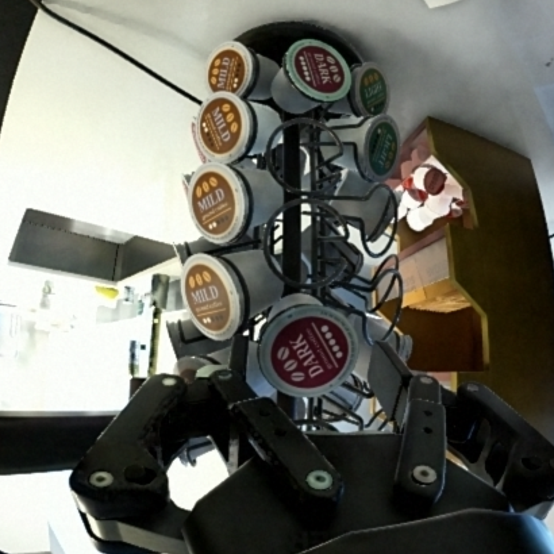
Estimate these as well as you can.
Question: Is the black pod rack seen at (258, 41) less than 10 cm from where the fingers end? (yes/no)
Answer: no

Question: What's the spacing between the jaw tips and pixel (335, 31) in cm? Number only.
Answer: 26.4

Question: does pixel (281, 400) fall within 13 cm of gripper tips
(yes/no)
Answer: yes

